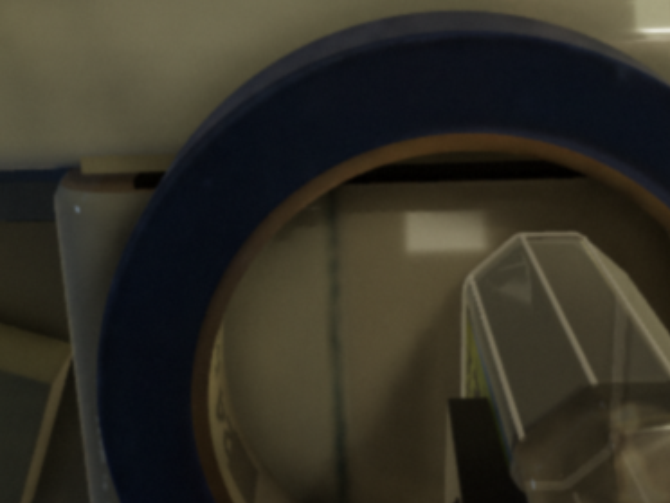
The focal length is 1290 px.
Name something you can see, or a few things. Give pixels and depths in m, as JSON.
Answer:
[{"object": "blue tape roll", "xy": [193, 491], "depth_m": 0.189}]

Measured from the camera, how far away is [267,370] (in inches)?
8.30

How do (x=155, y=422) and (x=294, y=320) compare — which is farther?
(x=294, y=320)

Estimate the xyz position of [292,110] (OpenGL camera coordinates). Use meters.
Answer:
(-0.005, 0.018, -0.173)

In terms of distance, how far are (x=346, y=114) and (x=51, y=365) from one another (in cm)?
23.6

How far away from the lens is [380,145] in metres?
0.174

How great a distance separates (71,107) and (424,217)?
0.056m

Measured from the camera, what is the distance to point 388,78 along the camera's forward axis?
0.562 ft

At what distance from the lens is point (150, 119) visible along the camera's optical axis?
0.201 metres

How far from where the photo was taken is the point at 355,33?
0.605 ft

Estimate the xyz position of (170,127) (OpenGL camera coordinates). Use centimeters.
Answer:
(-2.5, 1.9, -20.1)

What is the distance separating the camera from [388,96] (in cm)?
17.2

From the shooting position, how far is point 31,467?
38.8 cm

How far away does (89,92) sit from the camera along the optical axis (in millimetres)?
200

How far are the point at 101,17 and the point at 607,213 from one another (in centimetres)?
8.3

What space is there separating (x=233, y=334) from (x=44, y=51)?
0.169 ft
